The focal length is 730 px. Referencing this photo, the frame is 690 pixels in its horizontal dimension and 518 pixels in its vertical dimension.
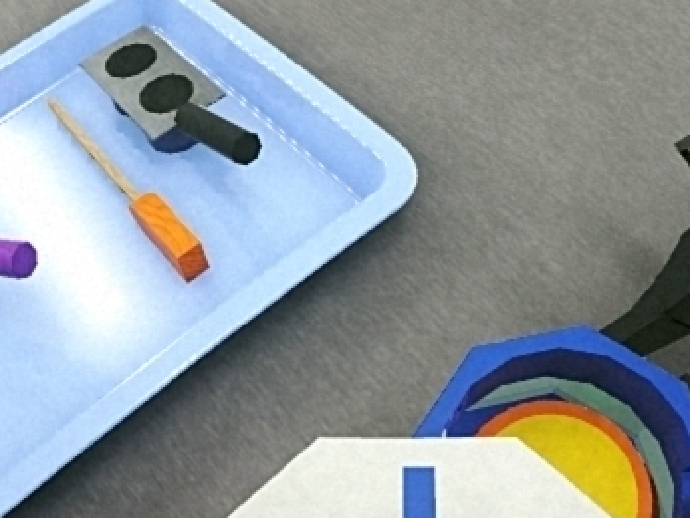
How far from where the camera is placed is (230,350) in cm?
33.7

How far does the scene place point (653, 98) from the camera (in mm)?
423

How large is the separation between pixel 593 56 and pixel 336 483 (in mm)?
410

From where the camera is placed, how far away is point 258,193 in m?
0.39

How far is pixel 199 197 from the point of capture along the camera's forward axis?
0.39 metres

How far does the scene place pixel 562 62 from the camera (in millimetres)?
440

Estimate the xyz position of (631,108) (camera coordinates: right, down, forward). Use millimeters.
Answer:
(174, -96, 418)

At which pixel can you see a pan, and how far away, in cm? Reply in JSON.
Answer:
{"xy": [141, 94], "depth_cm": 39.2}

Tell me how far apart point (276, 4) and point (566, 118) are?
21.0cm

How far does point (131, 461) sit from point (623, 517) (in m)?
0.22

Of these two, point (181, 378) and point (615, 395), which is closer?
point (615, 395)

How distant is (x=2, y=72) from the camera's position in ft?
1.37

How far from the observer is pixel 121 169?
15.72 inches

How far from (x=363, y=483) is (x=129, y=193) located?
29.8 cm

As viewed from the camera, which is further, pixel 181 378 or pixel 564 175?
pixel 564 175

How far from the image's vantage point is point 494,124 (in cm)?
41.0

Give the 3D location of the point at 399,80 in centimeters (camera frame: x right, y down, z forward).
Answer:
(3.2, -10.9, 43.2)

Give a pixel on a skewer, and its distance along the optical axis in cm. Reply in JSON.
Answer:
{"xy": [157, 217], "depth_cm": 35.0}
